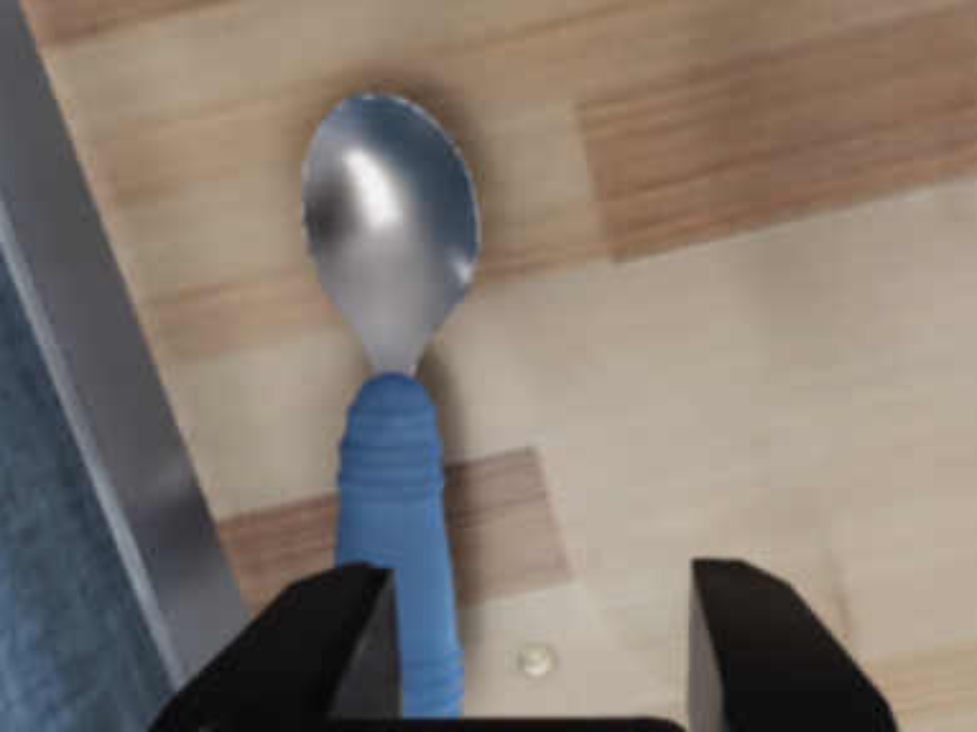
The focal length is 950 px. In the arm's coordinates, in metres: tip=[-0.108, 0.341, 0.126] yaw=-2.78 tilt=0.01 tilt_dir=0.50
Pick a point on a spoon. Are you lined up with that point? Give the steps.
Spoon: pixel (406, 276)
Where the gripper would land: (578, 461)
Gap right in the picture ~ -0.030 m
Gap up in the picture ~ 0.036 m
Picture right, in the arm's axes = (cos(yaw), sin(yaw)) = (cos(-2.78), sin(-2.78)) = (-0.935, -0.354)
Picture up, in the arm's axes = (-sin(yaw), cos(yaw)) = (0.354, -0.935)
Move = gap right * picture right + gap up * picture up = -0.030 * (-0.935, -0.354) + 0.036 * (0.354, -0.935) = (0.041, -0.023) m
Target = tip + move = (-0.108, 0.341) + (0.041, -0.023) = (-0.067, 0.318) m
Distance to move = sqrt(0.041**2 + (-0.023)**2) = 0.047 m
Lined up (within 0.02 m)? 0.047 >= 0.02, so no
